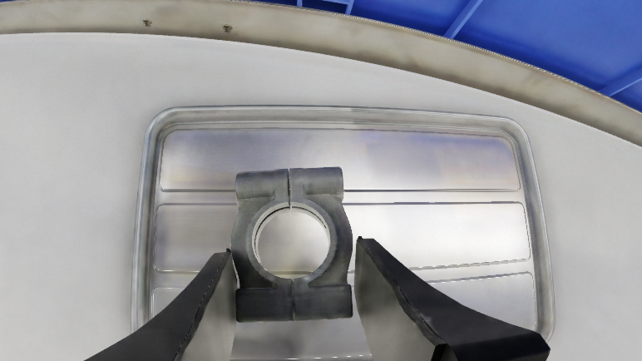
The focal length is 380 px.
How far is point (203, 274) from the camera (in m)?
0.103
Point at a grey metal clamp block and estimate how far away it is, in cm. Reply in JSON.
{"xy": [310, 192], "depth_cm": 12.6}
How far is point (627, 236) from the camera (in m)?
0.211
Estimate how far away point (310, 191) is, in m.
0.126
